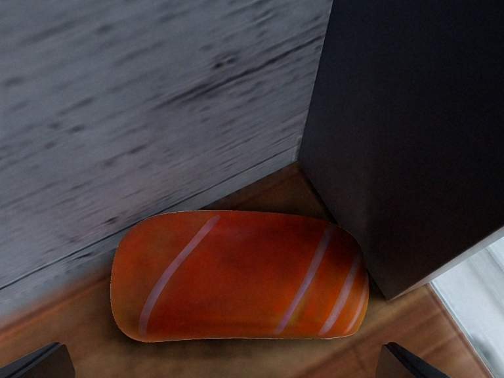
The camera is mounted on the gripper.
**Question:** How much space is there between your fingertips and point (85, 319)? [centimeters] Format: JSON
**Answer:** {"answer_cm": 4.8}

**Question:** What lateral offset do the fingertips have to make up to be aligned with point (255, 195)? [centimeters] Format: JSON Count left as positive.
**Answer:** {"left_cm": -0.7}

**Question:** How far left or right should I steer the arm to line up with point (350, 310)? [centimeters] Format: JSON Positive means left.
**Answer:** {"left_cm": -2.9}

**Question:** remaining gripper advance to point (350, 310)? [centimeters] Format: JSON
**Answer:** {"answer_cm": 1.5}

